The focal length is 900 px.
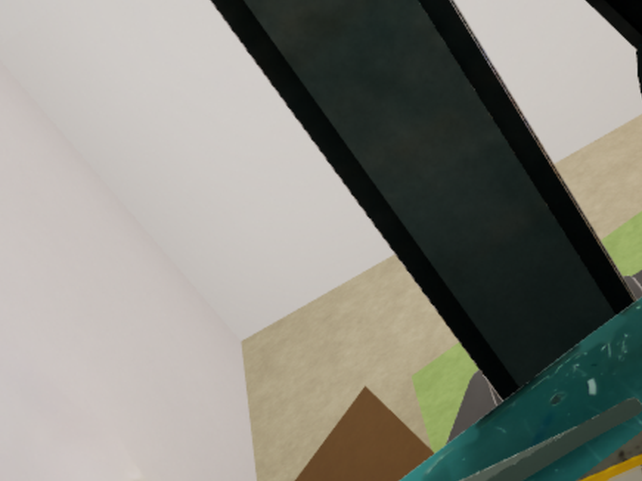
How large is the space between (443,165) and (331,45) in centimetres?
12.8

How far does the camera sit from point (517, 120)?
674 mm

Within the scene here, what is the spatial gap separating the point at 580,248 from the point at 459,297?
4.23 inches

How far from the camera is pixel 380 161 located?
2.238 feet

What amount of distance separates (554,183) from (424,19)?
17.0 centimetres

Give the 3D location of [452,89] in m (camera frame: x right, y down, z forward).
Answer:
(0.098, -0.113, 0.659)

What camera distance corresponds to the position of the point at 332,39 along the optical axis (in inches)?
25.25

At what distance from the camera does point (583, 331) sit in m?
0.75

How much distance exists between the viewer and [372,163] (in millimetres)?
683

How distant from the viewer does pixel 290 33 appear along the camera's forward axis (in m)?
0.64

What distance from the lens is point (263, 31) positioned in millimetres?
640

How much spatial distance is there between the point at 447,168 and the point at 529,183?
67 mm

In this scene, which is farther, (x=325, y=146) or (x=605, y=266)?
(x=605, y=266)

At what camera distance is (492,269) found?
0.72 meters

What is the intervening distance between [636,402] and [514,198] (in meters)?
0.34

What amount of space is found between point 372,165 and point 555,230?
0.526 feet

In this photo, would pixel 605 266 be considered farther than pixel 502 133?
Yes

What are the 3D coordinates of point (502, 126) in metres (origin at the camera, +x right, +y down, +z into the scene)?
(0.139, -0.088, 0.675)

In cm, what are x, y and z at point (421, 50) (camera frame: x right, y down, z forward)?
(7.3, -13.9, 64.6)

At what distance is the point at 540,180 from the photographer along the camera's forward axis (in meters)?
0.69
